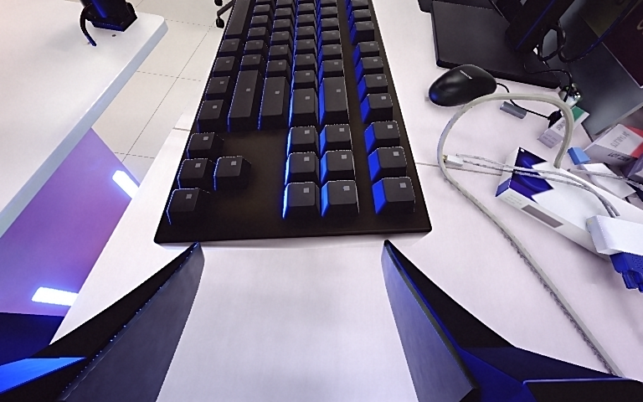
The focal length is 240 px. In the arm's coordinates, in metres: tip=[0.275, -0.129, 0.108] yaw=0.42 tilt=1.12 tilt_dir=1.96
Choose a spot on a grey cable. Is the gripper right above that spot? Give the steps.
Grey cable: pixel (598, 346)
Where the gripper would land: (295, 288)
Error right in the image: about 0.271 m
Error up in the image: about -0.050 m
Image right, in the arm's axes = (cos(yaw), sin(yaw)) = (cos(0.42), sin(0.42)) = (0.913, 0.408)
Image up, in the arm's axes = (-sin(yaw), cos(yaw)) = (-0.408, 0.913)
Move = error right * image right + error up * image up = 0.271 * (0.913, 0.408) + (-0.050) * (-0.408, 0.913) = (0.268, 0.065) m
New position = tip + move = (0.275, -0.129) + (0.268, 0.065) = (0.543, -0.064) m
Distance to move = sqrt(0.268^2 + 0.065^2) = 0.276 m
Lined up (within 0.02 m)? 0.276 >= 0.02, so no
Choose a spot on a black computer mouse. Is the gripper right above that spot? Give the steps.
Black computer mouse: pixel (464, 87)
Where the gripper would land: (295, 288)
Error right in the image: about 0.230 m
Error up in the image: about 0.268 m
Image right, in the arm's axes = (cos(yaw), sin(yaw)) = (cos(0.42), sin(0.42)) = (0.913, 0.408)
Image up, in the arm's axes = (-sin(yaw), cos(yaw)) = (-0.408, 0.913)
Move = error right * image right + error up * image up = 0.230 * (0.913, 0.408) + 0.268 * (-0.408, 0.913) = (0.101, 0.339) m
New position = tip + move = (0.275, -0.129) + (0.101, 0.339) = (0.376, 0.210) m
Distance to move = sqrt(0.101^2 + 0.339^2) = 0.354 m
Lined up (within 0.02 m)? 0.354 >= 0.02, so no
